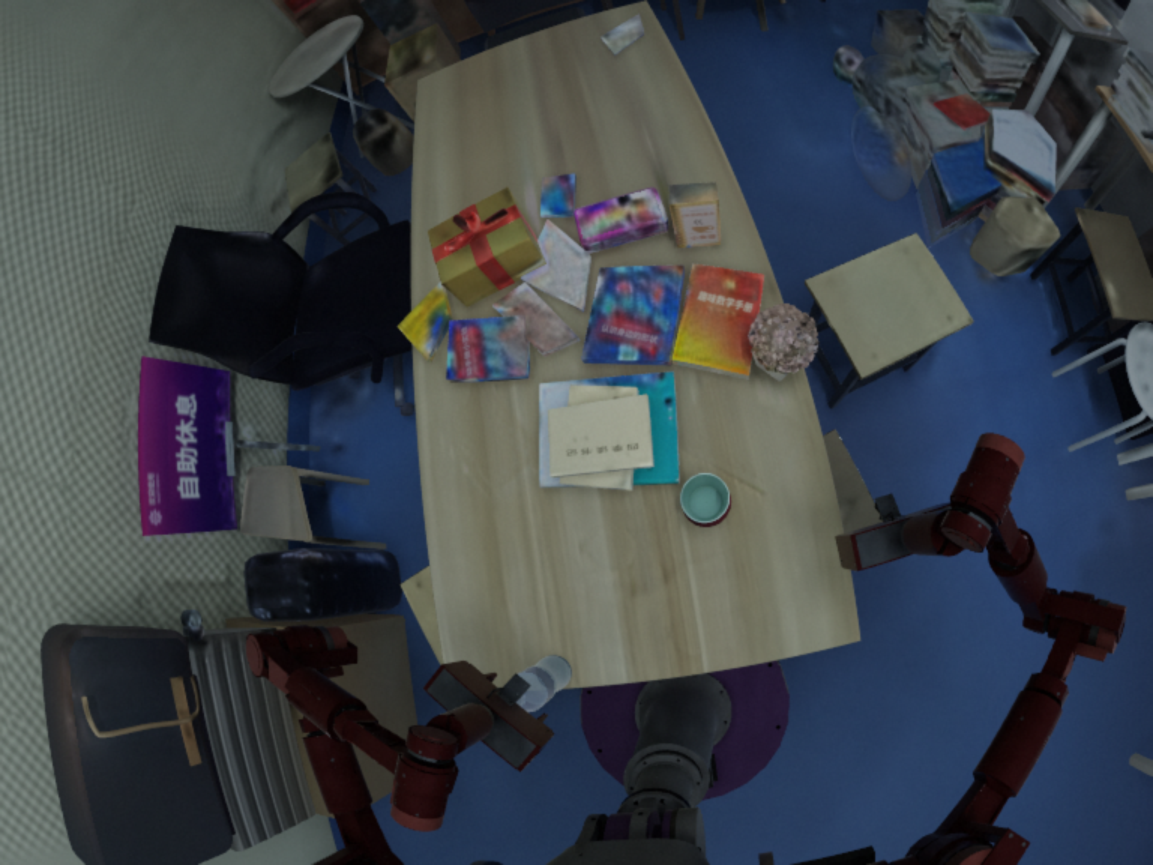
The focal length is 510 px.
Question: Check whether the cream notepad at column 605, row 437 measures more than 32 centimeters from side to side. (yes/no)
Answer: no

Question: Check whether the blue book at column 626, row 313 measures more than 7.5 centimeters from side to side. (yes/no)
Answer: yes

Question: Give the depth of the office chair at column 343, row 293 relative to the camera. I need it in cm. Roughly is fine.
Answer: 155 centimeters

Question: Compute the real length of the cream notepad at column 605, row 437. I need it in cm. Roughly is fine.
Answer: 18 centimeters

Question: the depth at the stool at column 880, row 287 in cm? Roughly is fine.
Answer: 112 centimeters

